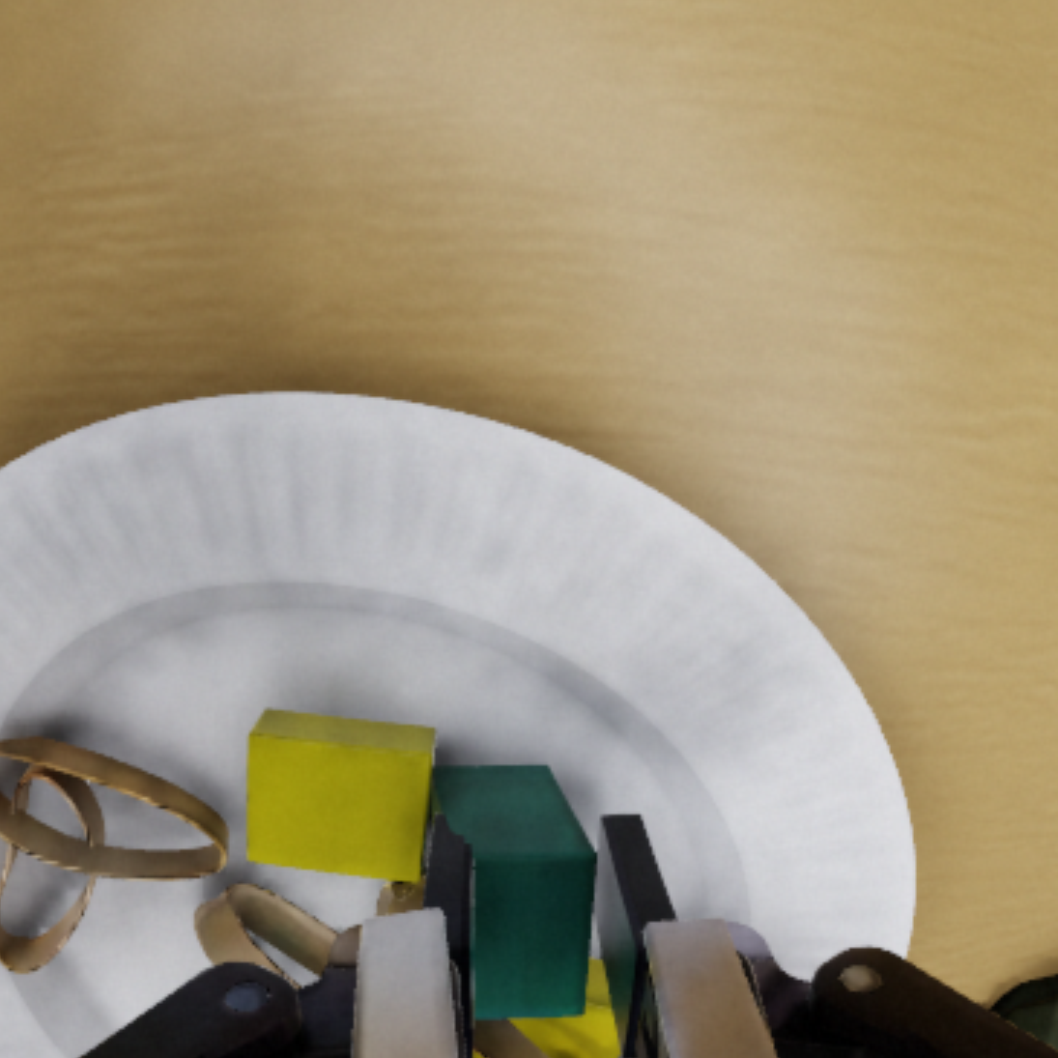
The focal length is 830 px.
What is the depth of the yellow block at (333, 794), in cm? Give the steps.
Actual span ≈ 3.2 cm
Opposite edges: (246, 784), (428, 805)
Apparent span = √((428 − 246)² + (805 − 784)²) = 183 px
Depth = focal length × actual span / apparent span = 830 × 3.2 / 183 = 14.5 cm
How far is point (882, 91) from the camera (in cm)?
12.6
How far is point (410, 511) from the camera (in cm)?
12.2
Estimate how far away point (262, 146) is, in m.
0.129
